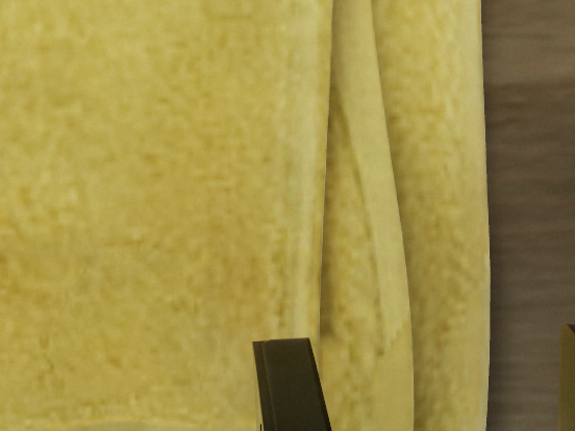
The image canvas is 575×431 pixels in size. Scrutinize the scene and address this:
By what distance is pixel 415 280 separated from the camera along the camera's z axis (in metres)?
0.236

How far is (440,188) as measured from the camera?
232mm

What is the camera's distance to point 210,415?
0.223 metres

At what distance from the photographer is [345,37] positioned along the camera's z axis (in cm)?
21.8

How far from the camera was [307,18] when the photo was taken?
0.672 feet

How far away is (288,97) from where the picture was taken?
211 millimetres

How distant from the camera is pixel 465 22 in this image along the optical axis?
22.1 cm

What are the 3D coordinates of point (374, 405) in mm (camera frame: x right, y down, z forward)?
(15, 33, 226)

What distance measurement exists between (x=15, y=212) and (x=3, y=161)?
11mm

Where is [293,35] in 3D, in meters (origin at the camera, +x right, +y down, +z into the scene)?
(0.001, -0.029, 0.206)

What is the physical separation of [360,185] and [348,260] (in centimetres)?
1.3

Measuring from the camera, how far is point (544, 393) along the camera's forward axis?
0.800 ft

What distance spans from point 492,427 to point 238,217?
0.227 ft

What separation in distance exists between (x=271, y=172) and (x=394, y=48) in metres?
0.031

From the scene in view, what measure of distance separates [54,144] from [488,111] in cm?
7.7

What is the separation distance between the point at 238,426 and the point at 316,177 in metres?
0.046

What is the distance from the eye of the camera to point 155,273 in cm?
21.8

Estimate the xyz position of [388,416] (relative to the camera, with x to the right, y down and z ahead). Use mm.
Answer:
(18, 36, 228)
